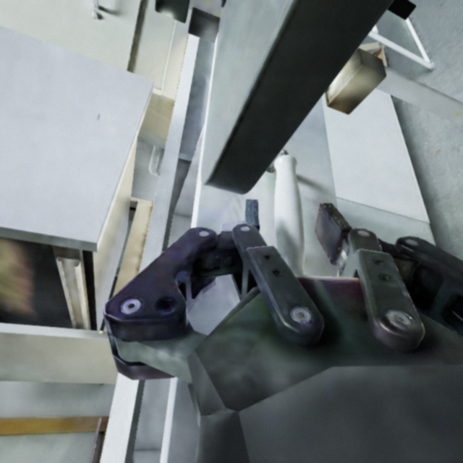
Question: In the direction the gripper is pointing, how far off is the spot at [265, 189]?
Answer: 54 mm.

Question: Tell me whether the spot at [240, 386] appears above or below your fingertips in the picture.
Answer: Below.

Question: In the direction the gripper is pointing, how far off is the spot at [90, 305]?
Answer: 177 mm.

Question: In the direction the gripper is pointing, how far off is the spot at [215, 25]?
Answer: 99 mm.

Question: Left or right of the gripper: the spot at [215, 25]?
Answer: Left.

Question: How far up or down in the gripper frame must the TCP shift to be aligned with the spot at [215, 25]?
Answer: Up by 113 mm.

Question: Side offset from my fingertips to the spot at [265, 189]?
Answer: Left by 9 mm.

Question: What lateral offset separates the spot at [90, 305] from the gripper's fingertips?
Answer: Left by 284 mm.

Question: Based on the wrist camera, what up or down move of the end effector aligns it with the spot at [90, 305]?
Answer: Down by 258 mm.

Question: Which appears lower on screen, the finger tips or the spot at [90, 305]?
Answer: The spot at [90, 305].

